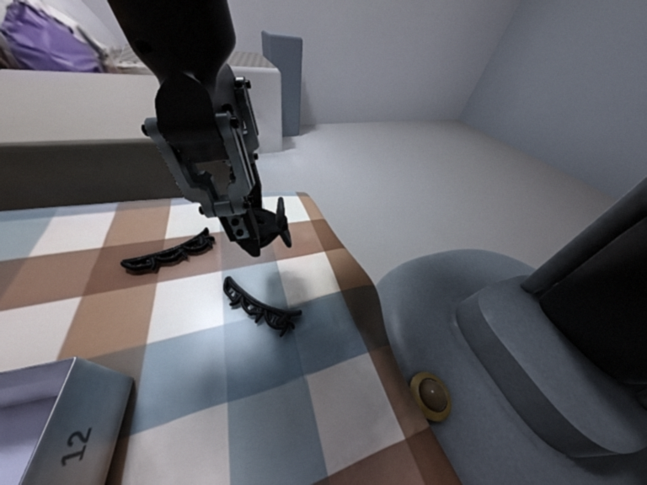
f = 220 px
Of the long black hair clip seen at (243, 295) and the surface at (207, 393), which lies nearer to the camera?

surface at (207, 393)

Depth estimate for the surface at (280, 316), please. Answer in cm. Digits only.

21.8

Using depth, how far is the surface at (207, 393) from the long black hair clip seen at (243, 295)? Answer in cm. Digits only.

8.5

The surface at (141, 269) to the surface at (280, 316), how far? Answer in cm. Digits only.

16.4

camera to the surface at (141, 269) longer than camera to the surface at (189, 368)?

Yes.

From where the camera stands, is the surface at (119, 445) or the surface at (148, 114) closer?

surface at (119, 445)

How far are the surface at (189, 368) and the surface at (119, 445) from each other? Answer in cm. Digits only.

5.6

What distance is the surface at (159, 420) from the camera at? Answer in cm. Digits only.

16.5

